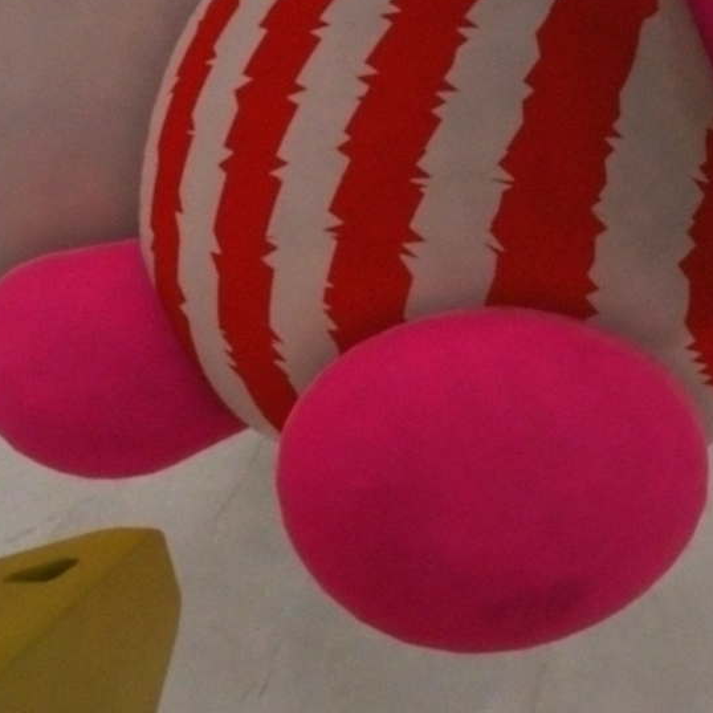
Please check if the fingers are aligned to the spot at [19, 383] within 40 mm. no
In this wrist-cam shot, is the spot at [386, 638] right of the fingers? no
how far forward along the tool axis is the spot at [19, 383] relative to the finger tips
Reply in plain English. Approx. 24 mm.
